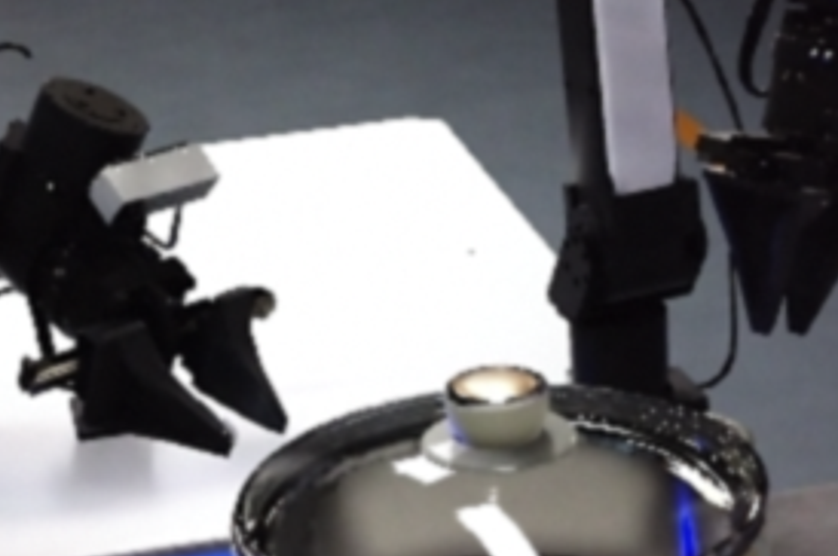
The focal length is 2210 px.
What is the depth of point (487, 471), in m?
0.950
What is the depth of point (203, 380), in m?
1.173
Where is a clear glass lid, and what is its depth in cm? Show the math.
Pixel: (588, 487)
Edge pixels: (236, 508), (767, 479)
Size in pixels = sqrt((767 - 236)^2 + (508 - 479)^2) = 532 px
Physical size: about 23.4 cm
Distance from the camera = focal length * physical size / size in pixels = 2210 * 23.4 / 532 = 97.2 cm
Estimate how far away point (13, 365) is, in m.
1.529
